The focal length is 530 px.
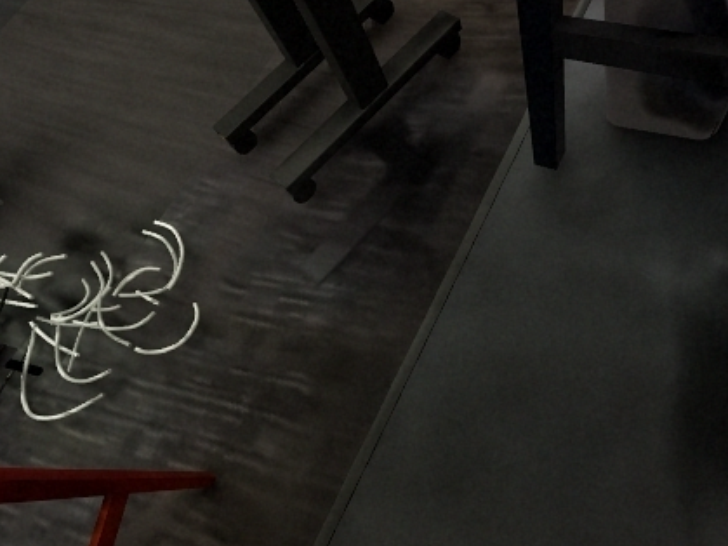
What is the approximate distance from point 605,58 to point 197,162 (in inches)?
38.41

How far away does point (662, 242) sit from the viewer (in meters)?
0.857

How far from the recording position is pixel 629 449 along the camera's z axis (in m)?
0.757

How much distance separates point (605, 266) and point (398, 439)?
46.3 centimetres

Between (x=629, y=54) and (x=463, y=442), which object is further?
(x=463, y=442)

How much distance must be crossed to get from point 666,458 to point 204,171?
3.706ft

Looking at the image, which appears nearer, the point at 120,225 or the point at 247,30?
the point at 120,225

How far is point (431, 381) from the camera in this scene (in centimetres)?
91.1

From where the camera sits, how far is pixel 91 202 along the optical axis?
140.8 centimetres

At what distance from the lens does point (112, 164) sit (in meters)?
1.443

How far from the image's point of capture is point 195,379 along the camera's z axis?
1.083 metres

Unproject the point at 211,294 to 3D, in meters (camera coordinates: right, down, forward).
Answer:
(-0.312, 0.044, 1.155)

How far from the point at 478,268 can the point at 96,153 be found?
3.565 ft

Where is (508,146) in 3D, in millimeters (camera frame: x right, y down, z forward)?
(295, -257, 1043)

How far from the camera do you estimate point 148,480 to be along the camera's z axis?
2.722 feet

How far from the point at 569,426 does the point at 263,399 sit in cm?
54.7

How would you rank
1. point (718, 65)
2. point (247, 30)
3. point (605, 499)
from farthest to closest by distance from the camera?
point (247, 30)
point (605, 499)
point (718, 65)

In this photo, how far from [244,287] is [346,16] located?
1.848 feet

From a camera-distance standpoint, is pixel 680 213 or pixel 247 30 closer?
pixel 680 213

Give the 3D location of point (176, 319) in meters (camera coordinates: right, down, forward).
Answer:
(-0.382, 0.095, 1.161)

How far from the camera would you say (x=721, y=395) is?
737mm

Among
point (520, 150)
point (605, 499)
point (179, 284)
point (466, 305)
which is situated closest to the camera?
point (605, 499)

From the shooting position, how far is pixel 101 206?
1.390 metres
